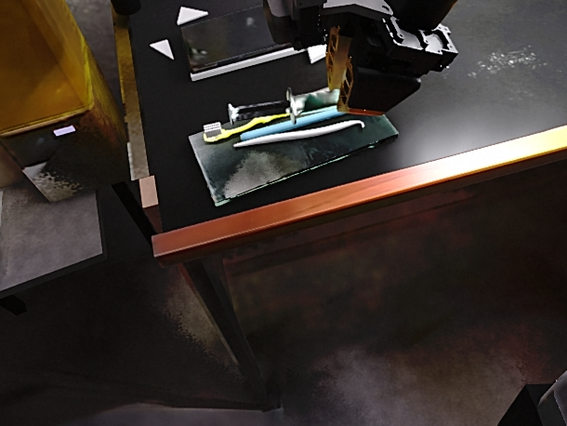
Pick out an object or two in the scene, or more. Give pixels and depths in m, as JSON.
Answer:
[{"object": "glass slab", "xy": [227, 174], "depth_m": 0.426}, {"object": "syringe", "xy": [292, 103], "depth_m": 0.377}, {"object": "white dental probe", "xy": [274, 137], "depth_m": 0.441}, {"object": "box", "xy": [63, 168], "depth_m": 0.649}]

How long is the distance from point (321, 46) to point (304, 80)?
2.08 inches

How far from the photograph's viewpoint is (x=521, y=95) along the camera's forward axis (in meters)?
0.47

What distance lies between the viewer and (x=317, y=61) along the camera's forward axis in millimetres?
522

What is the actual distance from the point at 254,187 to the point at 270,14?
0.16 metres

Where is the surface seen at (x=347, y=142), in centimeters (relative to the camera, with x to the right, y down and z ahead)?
(6.3, -7.0, 43.9)

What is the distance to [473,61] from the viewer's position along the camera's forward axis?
0.51 metres

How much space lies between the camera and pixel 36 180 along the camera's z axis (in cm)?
65.0

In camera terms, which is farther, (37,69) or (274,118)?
(37,69)

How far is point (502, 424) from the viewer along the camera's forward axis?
0.20 metres

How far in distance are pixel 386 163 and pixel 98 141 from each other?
42.4 cm

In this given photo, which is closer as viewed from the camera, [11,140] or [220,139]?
[220,139]

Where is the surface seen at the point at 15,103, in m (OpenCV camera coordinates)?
(-0.338, -0.137, 0.547)

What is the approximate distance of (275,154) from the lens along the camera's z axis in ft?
1.43

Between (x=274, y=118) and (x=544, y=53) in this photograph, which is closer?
(x=274, y=118)

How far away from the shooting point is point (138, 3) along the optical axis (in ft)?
1.97

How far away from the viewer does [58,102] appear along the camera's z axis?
0.56 m

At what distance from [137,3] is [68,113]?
17.4 centimetres
